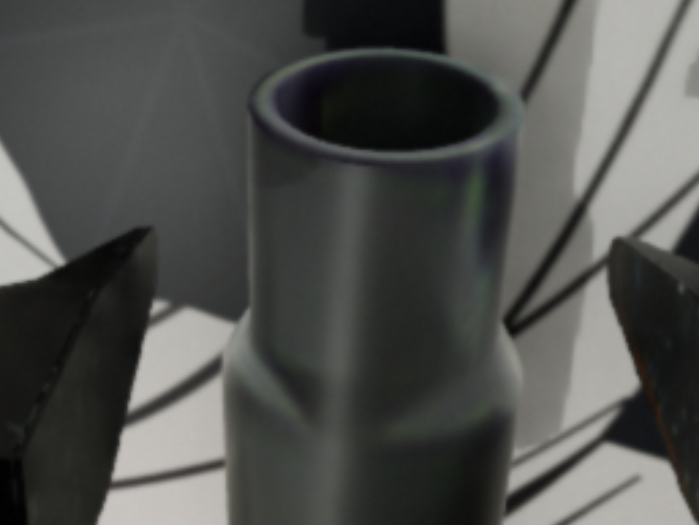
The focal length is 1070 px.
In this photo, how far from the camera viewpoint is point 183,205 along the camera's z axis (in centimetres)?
17.1

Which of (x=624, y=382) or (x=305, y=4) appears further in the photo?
(x=624, y=382)

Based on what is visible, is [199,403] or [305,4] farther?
[199,403]

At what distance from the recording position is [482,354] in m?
0.141

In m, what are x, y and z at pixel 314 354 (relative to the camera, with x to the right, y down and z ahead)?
(-0.005, 0.012, 0.135)

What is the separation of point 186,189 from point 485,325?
57 mm

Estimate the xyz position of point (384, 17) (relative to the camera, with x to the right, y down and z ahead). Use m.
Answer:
(0.005, -0.034, 0.148)

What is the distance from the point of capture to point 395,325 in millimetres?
130

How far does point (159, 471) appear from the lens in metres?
0.205

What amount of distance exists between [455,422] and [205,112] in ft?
0.197

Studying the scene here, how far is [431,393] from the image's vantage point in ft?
0.450

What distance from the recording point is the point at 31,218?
0.580 feet

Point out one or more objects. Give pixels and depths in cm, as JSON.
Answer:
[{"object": "dark grey pipe reducer", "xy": [425, 167], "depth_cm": 11.9}]

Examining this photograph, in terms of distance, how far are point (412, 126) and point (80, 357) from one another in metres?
0.072

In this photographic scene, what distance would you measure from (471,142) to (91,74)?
0.219ft

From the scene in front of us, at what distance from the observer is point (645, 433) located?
0.593 feet

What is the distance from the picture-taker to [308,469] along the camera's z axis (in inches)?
5.49
